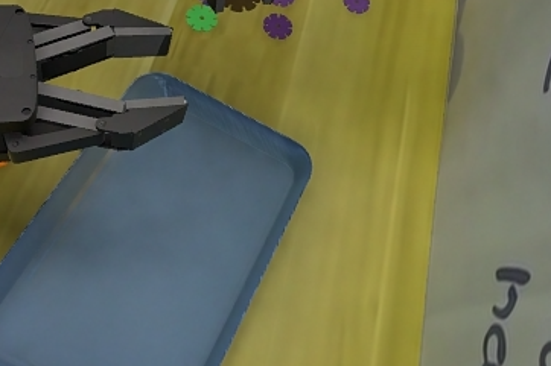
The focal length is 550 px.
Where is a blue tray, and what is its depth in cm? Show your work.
Position in the image: (162, 312)
Edges: (41, 206), (247, 309)
Size in the image = √((247 − 41)² + (309 − 206)²) = 230 px
Physical size ≈ 18.5 cm
Distance from the camera = focal length × physical size ÷ size in the image = 550 × 18.5 ÷ 230 = 44.2 cm
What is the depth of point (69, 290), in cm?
44.2
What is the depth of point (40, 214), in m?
0.428
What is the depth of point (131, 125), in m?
0.333
